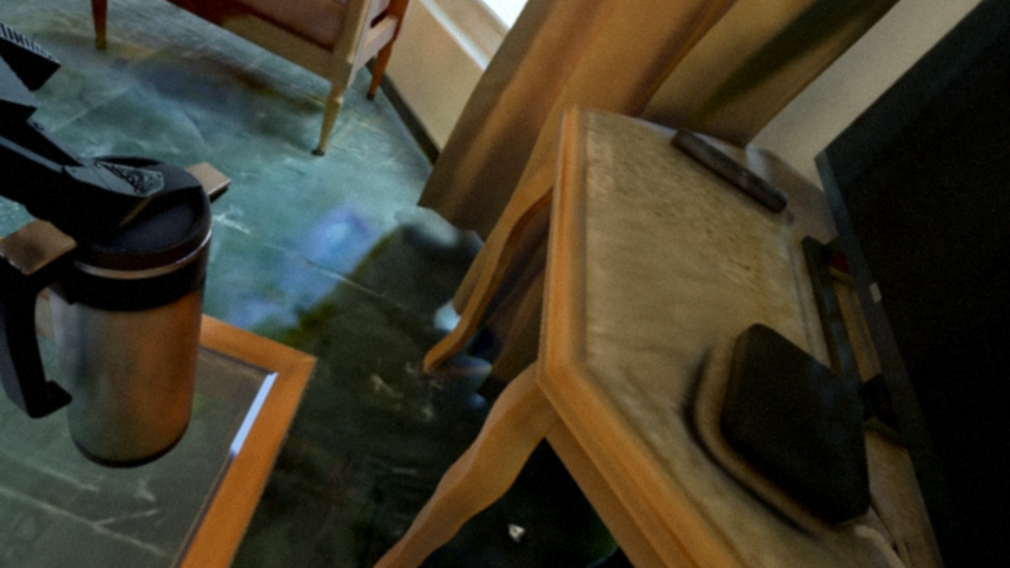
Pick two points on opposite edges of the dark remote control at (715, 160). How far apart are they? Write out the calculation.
Physical size ~ 17.5 cm
Opposite edges: (675, 133), (785, 207)
Size in pixels = sqrt((785 - 675)**2 + (207 - 133)**2) = 133 px
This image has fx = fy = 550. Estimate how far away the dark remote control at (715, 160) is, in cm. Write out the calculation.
Distance from the camera = focal length * physical size / size in pixels = 550 * 17.5 / 133 = 72.4 cm
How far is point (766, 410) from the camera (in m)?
0.414
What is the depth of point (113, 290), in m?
0.352
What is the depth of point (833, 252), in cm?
67.5
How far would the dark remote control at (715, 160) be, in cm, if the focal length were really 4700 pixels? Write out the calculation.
Distance from the camera = focal length * physical size / size in pixels = 4700 * 17.5 / 133 = 618.4 cm
